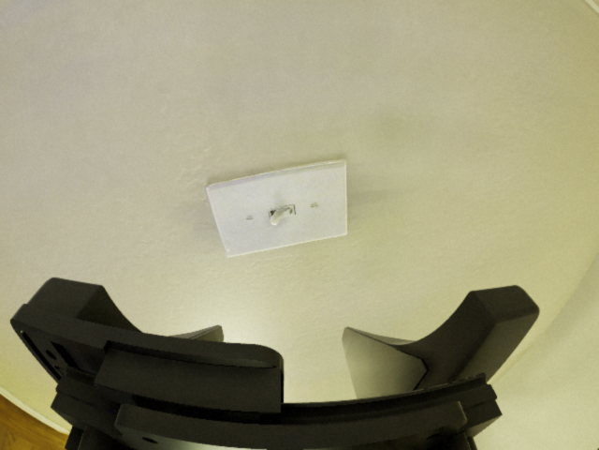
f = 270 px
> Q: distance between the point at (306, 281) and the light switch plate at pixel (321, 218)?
It's about 3.4in.
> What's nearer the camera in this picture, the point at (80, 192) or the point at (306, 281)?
The point at (80, 192), I think.
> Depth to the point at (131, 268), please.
Looks like 10.0in.
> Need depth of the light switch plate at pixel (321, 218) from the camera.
Roughly 10.1in from the viewpoint.
